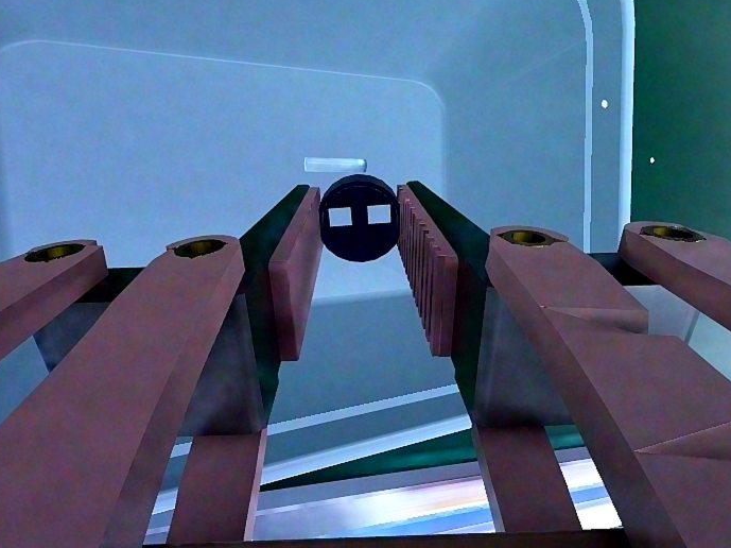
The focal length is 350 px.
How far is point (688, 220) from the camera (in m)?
0.21
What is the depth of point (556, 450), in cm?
18.4
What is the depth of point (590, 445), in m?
0.02
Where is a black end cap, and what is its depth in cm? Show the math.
Pixel: (349, 244)
Edges: (359, 174), (359, 262)
Span in pixels = 262 - 174 = 88 px
Physical span ~ 2.7 cm
Distance = focal length * physical span / span in pixels = 350 * 2.7 / 88 = 10.7 cm
